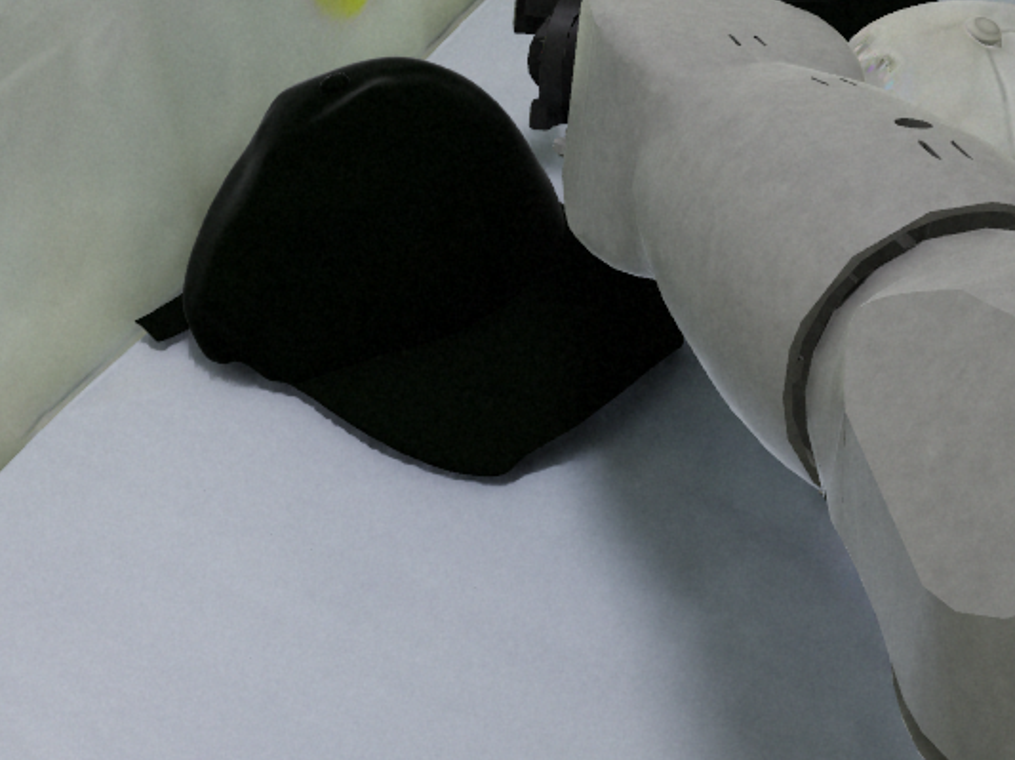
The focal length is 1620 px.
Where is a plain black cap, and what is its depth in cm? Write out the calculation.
Position in the image: (438, 252)
Opposite edges: (236, 162), (614, 397)
Span in the image = √((614 - 236)² + (397 - 162)²) = 445 px
True span ≈ 22.3 cm
Distance = focal length × true span / span in the image = 1620 × 22.3 / 445 = 81.2 cm
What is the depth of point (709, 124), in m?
0.51
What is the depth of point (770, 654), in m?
0.66
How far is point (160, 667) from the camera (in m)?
0.70
